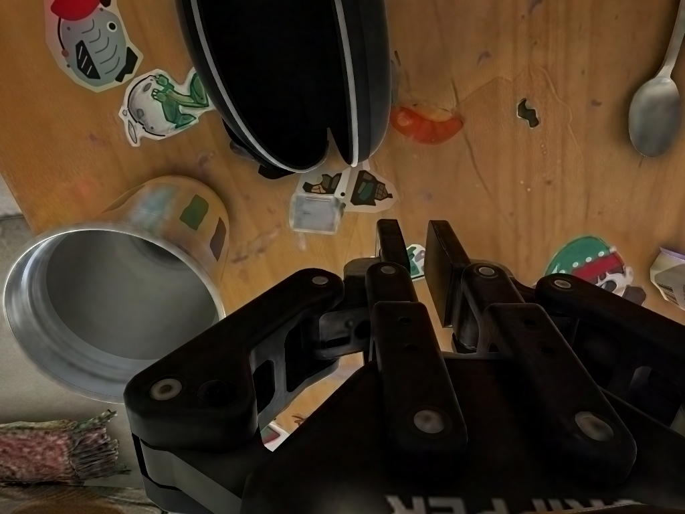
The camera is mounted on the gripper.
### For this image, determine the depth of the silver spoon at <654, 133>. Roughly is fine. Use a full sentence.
The distance from the camera to the silver spoon at <654, 133> is 31 cm.

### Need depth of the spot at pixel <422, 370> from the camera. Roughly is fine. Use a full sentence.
From the lens, the spot at pixel <422, 370> is about 8 cm away.

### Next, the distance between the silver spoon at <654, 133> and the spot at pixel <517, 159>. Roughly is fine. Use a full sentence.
Going straight from the silver spoon at <654, 133> to the spot at pixel <517, 159> covers 9 cm.

